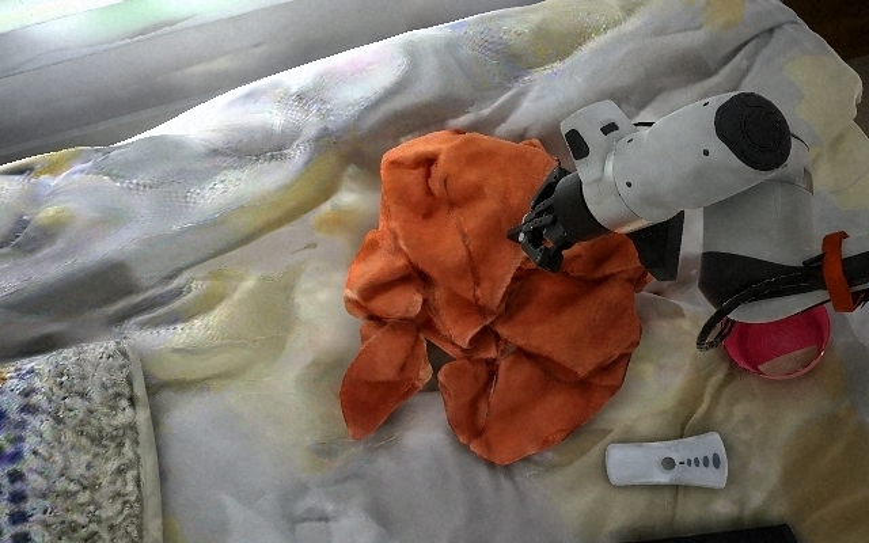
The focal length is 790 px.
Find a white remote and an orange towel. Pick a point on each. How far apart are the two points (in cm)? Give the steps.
White remote: pixel (675, 462), depth ≈ 88.9 cm
Orange towel: pixel (577, 316), depth ≈ 94.5 cm
Offset in the image plane ≈ 19.0 cm
Depth offset = 94.5 - 88.9 = 5.6 cm
Straight-line distance = √(offset in the image plane² + depth offset²) = √(19.0² + 5.6²) = 19.8 cm
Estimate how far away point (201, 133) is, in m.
1.075
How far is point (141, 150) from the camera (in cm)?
109.5
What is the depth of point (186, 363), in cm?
101.9
